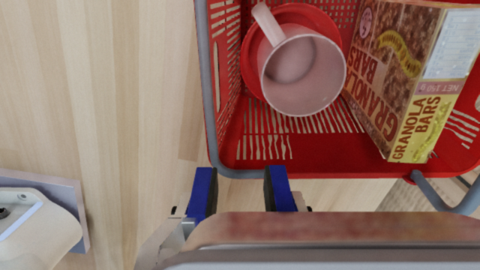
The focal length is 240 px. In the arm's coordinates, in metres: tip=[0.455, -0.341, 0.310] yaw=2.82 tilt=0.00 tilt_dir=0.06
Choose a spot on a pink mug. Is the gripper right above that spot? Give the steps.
Pink mug: pixel (294, 81)
Where the gripper would land: (240, 71)
Offset right in the image ≈ 0.073 m
Offset up in the image ≈ -0.010 m
Image right, in the arm's axes = (cos(yaw), sin(yaw)) = (cos(2.82), sin(2.82)) = (-0.949, 0.316)
Image up, in the arm's axes = (-sin(yaw), cos(yaw)) = (-0.316, -0.949)
Move = offset right × image right + offset up × image up = 0.073 × (-0.949, 0.316) + (-0.010) × (-0.316, -0.949) = (-0.066, 0.033) m
Target = tip + move = (0.455, -0.341) + (-0.066, 0.033) = (0.389, -0.308) m
Length of the move = √((-0.066)² + 0.033²) = 0.074 m
Lined up (within 0.02 m)? 0.074 ≥ 0.02, so no
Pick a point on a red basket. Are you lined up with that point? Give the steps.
Red basket: pixel (316, 150)
Where the gripper would land: (240, 71)
Offset right in the image ≈ 0.086 m
Offset up in the image ≈ -0.060 m
Image right, in the arm's axes = (cos(yaw), sin(yaw)) = (cos(2.82), sin(2.82)) = (-0.949, 0.316)
Image up, in the arm's axes = (-sin(yaw), cos(yaw)) = (-0.316, -0.949)
Move = offset right × image right + offset up × image up = 0.086 × (-0.949, 0.316) + (-0.060) × (-0.316, -0.949) = (-0.063, 0.084) m
Target = tip + move = (0.455, -0.341) + (-0.063, 0.084) = (0.392, -0.257) m
Length of the move = √((-0.063)² + 0.084²) = 0.105 m
Lined up (within 0.02 m)? 0.105 ≥ 0.02, so no
